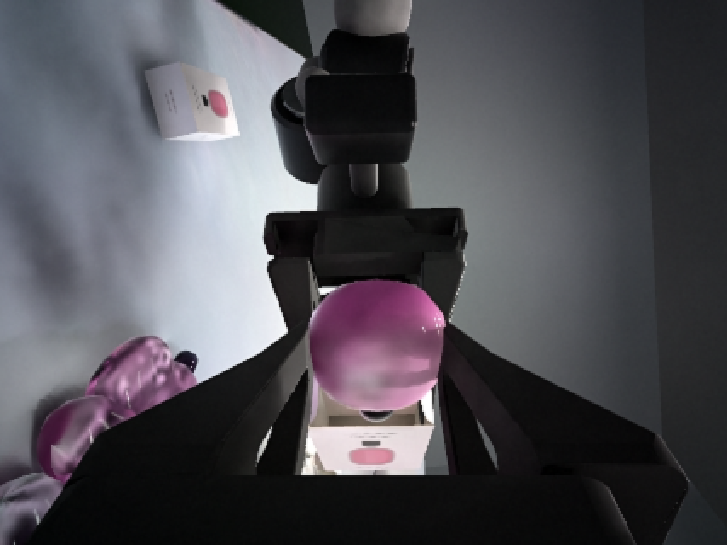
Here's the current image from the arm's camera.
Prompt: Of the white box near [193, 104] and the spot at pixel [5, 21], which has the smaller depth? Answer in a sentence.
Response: Of the two, the white box near [193, 104] and the spot at pixel [5, 21], the one nearest the camera is the spot at pixel [5, 21].

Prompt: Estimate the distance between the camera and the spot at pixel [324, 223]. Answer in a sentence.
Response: The camera sees the spot at pixel [324, 223] at a depth of 9.4 in.

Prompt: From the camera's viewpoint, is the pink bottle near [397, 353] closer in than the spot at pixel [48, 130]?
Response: yes

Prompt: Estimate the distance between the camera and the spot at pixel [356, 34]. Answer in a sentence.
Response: From where the picture was taken, the spot at pixel [356, 34] is about 12.9 in away.

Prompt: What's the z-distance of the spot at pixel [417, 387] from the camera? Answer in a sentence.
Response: From the lens, the spot at pixel [417, 387] is about 5.6 in away.

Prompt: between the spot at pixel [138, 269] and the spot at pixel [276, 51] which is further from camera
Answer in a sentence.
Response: For the spot at pixel [138, 269] versus the spot at pixel [276, 51], the deeper object is the spot at pixel [276, 51].

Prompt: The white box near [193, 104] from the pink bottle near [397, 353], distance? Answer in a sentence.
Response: The 3D distance between the white box near [193, 104] and the pink bottle near [397, 353] comes to 11.5 in.

